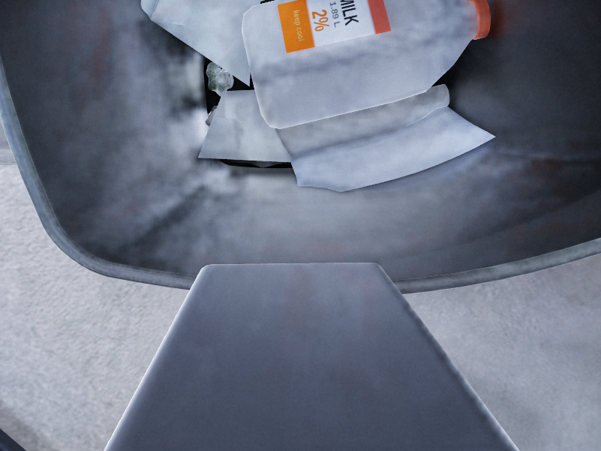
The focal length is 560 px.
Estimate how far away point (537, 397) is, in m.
0.94
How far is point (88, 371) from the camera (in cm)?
92.0
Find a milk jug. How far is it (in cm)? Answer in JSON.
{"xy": [389, 55], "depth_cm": 54.0}
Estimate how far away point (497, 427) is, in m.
0.10
